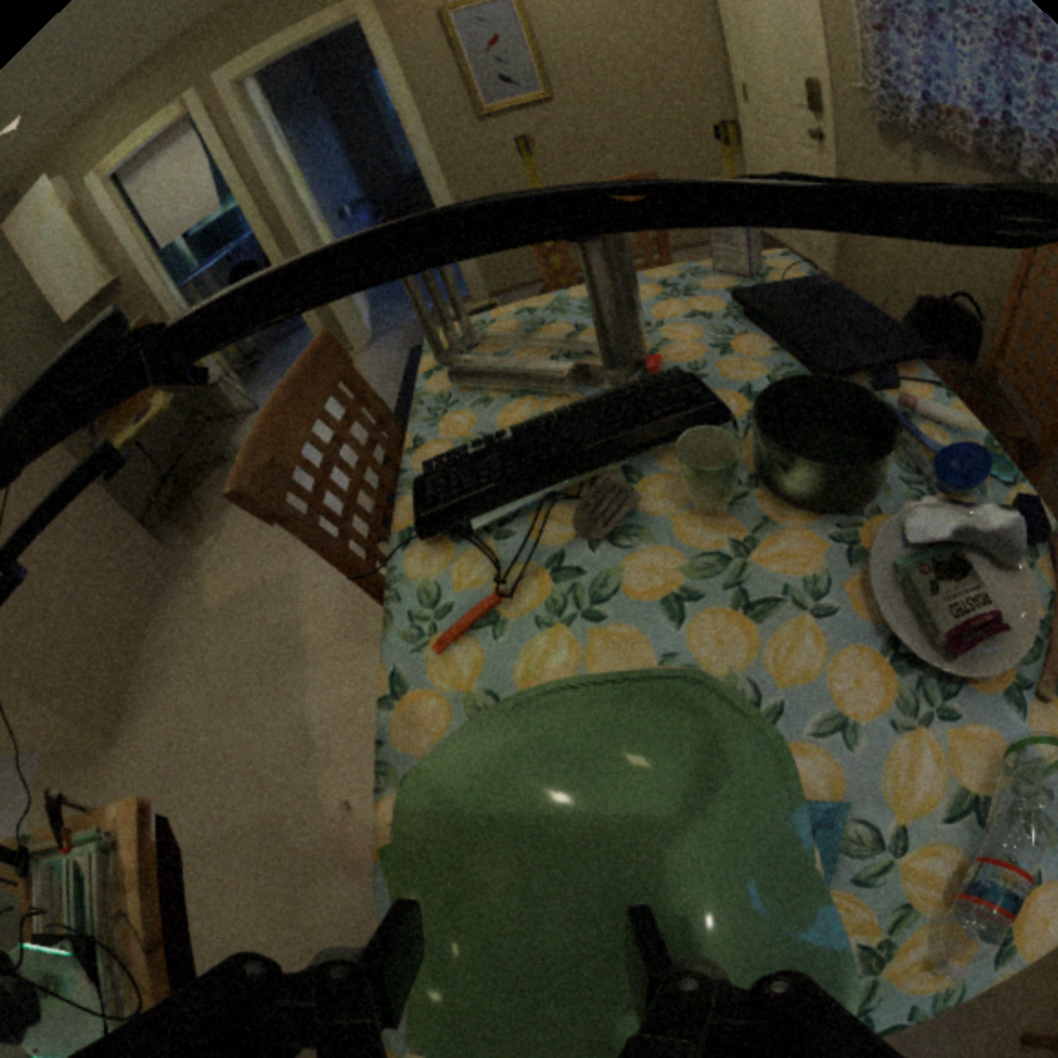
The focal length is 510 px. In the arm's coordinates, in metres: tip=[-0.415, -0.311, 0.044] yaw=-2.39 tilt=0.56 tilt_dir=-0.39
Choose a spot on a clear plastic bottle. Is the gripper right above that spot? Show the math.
Clear plastic bottle: at (996, 909)
Where the gripper would land: (572, 914)
Gap right in the picture ≈ 0.298 m
Gap up in the picture ≈ -0.071 m
Picture right, in the arm's axes = (cos(yaw), sin(yaw)) = (cos(-2.39), sin(-2.39)) = (-0.731, -0.683)
Picture up, in the arm's axes = (-sin(yaw), cos(yaw)) = (0.683, -0.731)
Move = gap right × picture right + gap up × picture up = 0.298 × (-0.731, -0.683) + (-0.071) × (0.683, -0.731) = (-0.266, -0.152) m
Target = tip + move = (-0.415, -0.311) + (-0.266, -0.152) = (-0.681, -0.463) m
Length of the move = √((-0.266)² + (-0.152)²) = 0.306 m
Lined up (within 0.02 m)? 0.306 ≥ 0.02, so no
